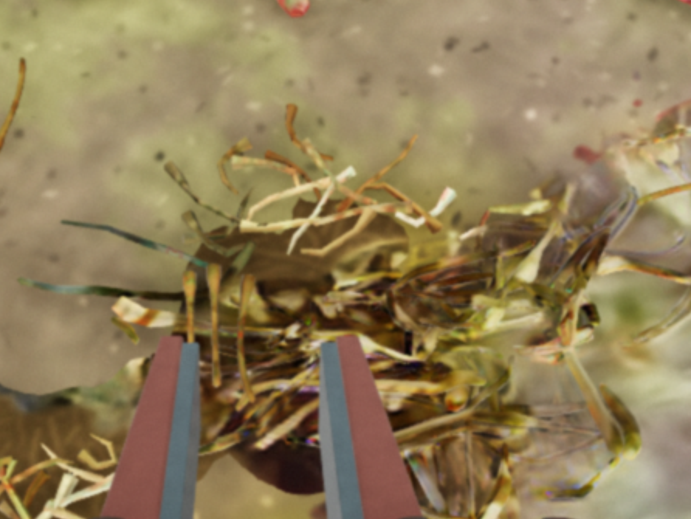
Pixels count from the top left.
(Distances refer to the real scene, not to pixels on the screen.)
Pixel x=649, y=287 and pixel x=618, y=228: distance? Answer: That's roughly 19 millimeters.
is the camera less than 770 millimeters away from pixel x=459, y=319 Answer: Yes.
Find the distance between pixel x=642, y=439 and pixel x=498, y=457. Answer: Roughly 38 millimeters.
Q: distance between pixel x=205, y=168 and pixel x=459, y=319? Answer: My estimate is 91 millimeters.
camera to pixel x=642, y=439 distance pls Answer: 302 millimeters or so.
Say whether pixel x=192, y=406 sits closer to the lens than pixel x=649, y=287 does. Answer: Yes.
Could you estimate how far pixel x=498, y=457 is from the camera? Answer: Pixel x=498, y=457 sits about 301 millimeters away.
